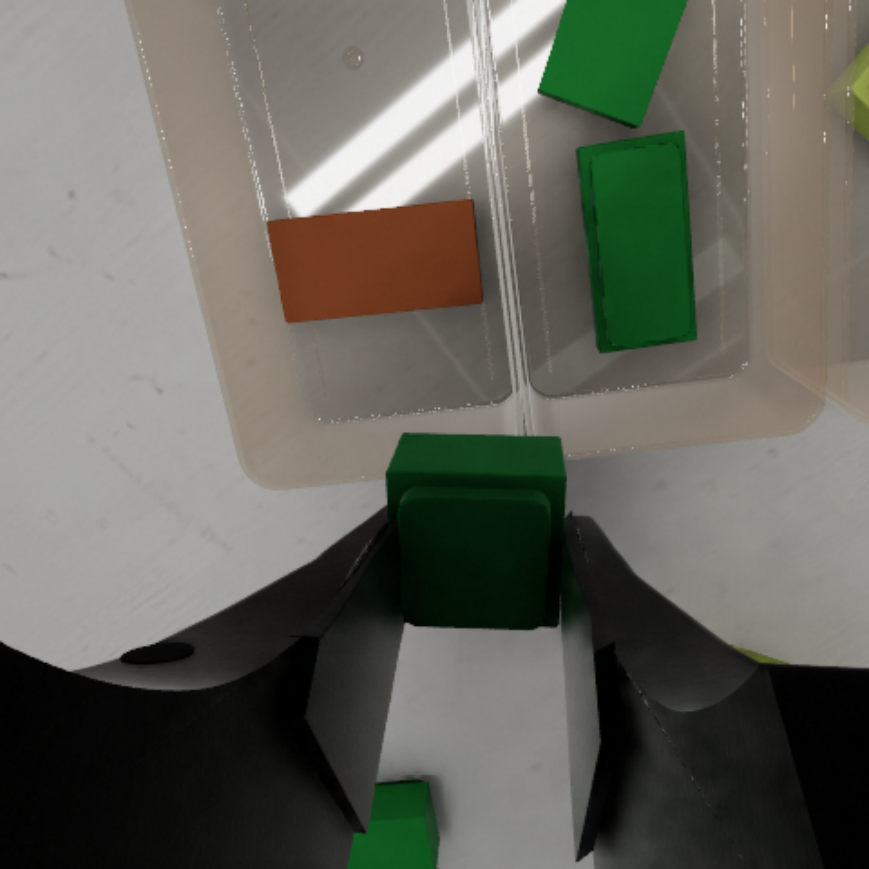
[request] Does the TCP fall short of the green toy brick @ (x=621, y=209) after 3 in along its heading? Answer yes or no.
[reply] Yes
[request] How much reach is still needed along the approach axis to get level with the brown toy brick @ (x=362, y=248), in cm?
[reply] 11.0 cm along the approach axis.
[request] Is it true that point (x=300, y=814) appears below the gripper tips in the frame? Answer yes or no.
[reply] Yes.
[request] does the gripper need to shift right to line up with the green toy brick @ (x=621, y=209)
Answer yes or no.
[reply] Yes
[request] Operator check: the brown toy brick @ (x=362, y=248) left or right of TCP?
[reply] From what I can see, left.
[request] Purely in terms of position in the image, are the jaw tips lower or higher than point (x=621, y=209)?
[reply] The jaw tips are lower in the image.
